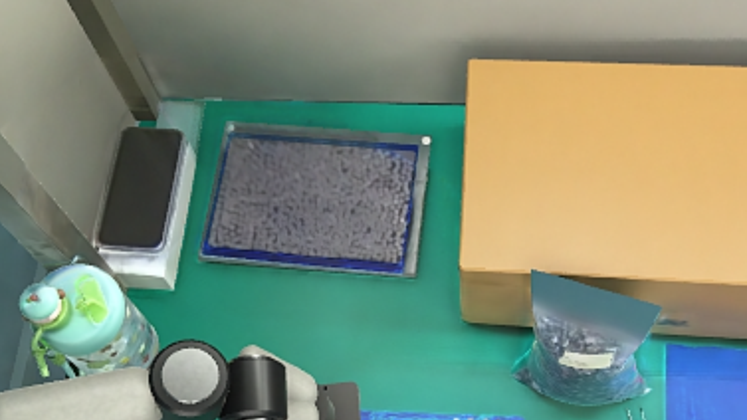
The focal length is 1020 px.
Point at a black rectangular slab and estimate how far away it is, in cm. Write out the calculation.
Location: (145, 155)
Edge pixels: (109, 183), (174, 196)
Size in the image = √((174 - 109)² + (196 - 183)²) = 66 px
Real size ≈ 7.9 cm
Distance from the camera = focal length · real size / size in the image = 1020 · 7.9 / 66 = 122.1 cm
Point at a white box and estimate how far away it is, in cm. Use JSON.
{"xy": [167, 266], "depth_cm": 114.1}
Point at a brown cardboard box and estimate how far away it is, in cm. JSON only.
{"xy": [633, 177], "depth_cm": 102.3}
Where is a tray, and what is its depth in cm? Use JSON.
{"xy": [369, 137], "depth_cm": 123.0}
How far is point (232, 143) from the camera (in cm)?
122.9
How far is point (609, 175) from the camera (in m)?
1.026
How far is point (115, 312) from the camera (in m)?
0.992
